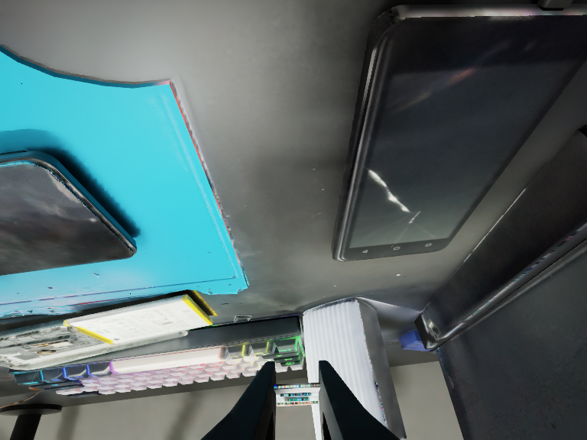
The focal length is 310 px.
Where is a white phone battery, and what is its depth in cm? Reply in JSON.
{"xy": [147, 321], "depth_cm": 25.7}
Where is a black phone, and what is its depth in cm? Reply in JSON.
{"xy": [431, 163], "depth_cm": 14.1}
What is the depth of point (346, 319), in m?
0.282
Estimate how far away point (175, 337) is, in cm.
31.2
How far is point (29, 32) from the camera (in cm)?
9.3
